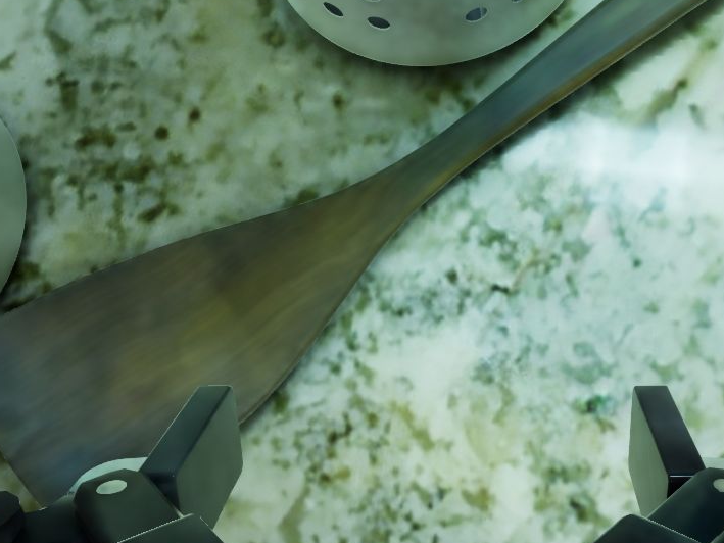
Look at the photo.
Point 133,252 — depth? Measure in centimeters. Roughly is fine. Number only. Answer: 29
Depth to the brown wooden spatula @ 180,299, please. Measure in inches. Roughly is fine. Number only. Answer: 11
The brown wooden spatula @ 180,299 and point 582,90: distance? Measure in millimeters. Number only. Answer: 151
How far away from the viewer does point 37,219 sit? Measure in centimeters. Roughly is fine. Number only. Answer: 30
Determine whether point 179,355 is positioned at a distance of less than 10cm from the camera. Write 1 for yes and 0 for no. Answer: 0
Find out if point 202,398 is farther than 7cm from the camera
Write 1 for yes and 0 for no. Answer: 1
